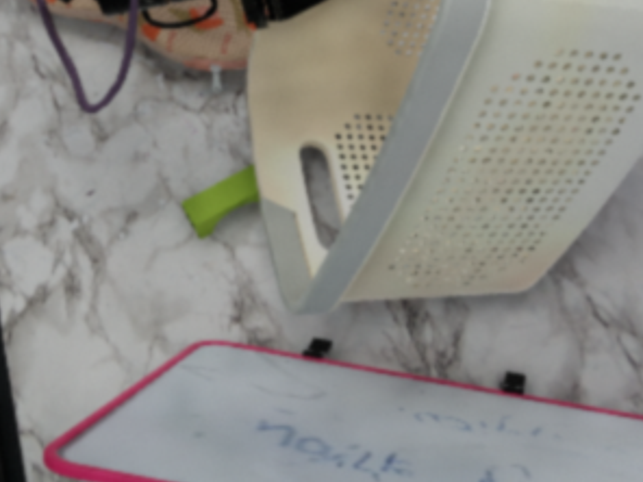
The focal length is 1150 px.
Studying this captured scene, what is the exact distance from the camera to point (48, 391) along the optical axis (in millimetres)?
952

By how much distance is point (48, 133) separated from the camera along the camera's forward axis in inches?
41.99

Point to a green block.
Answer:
(233,194)

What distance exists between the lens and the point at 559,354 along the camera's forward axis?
0.923 metres

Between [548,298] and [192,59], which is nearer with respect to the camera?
[548,298]

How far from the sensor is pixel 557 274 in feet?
3.131

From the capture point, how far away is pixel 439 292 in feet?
2.862

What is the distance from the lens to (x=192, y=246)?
100.0 centimetres

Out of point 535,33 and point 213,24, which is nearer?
point 535,33

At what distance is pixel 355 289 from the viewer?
0.840 metres

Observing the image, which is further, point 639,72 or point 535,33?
point 639,72

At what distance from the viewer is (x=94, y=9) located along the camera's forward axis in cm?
108.4

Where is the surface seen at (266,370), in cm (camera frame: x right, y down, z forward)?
(-4.1, 9.5, 86.4)

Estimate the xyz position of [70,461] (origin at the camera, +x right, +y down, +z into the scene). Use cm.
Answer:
(-13.6, 12.0, 64.5)

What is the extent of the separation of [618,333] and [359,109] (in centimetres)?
29.3

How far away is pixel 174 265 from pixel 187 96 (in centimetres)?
17.3

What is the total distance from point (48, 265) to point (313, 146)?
248 mm

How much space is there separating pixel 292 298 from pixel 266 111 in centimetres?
19.1
